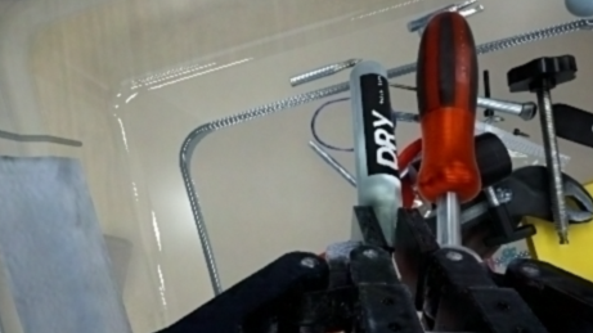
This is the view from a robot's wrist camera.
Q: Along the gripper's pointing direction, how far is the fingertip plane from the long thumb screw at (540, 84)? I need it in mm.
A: 102 mm.
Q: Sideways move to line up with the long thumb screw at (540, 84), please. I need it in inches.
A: Right: 4.0 in.
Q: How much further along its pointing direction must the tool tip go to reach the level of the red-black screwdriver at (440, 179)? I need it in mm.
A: 41 mm.
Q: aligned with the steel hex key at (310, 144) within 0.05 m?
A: Yes.
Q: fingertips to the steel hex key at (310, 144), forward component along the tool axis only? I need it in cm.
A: 10.4 cm.
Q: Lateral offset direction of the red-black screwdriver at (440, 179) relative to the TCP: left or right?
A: Right.
